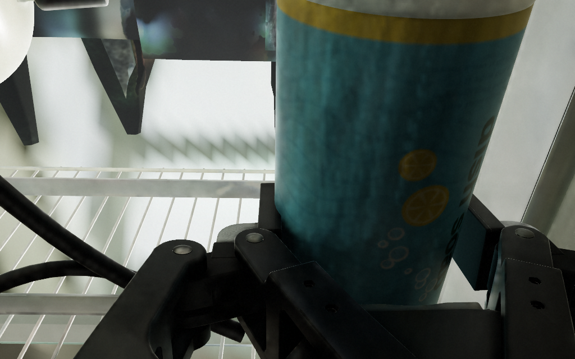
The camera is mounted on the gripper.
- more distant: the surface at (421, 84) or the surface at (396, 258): the surface at (396, 258)
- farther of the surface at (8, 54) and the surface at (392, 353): the surface at (8, 54)
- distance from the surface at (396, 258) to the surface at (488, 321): 3.2 cm
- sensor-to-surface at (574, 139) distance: 20.7 cm
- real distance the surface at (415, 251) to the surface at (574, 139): 13.1 cm
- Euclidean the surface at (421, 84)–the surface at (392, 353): 5.3 cm
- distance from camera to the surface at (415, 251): 12.4 cm
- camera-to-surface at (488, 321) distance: 9.6 cm
